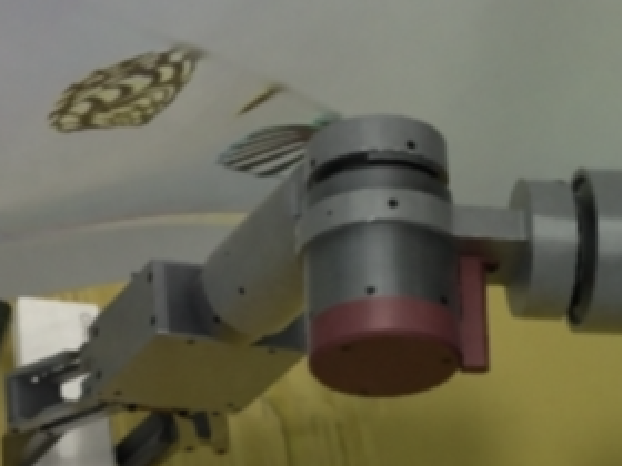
- Compute the depth of point (565, 298) in camera coordinates.
- 1.19 m
- Can you estimate how far point (172, 313) is from point (565, 298)?
- 0.22 m
- Please tell me the depth of point (156, 396) as seen from the camera.
- 1.37 m
- Let me check the distance from point (469, 302) to point (409, 180).
- 0.06 m
- Nearer to camera: point (83, 349), or point (469, 302)?
- Point (469, 302)
- Find the distance between point (172, 313) and the camera.
- 1.31 m
- What is the distance between point (216, 309) and point (156, 396), measured point to point?
- 0.09 m
